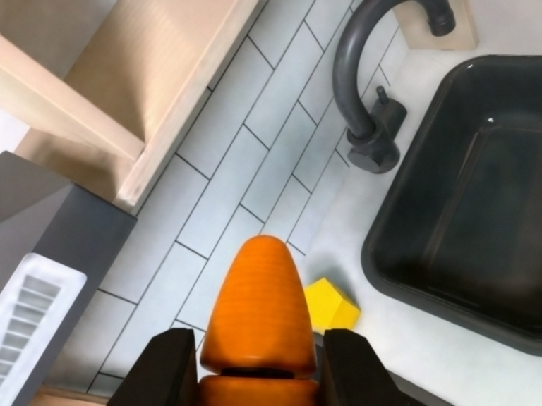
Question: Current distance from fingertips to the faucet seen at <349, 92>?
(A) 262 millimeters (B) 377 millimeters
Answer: (A)

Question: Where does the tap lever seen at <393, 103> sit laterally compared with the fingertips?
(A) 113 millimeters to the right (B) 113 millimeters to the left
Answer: (A)

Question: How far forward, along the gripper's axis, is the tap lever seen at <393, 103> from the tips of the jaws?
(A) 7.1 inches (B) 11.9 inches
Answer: (B)

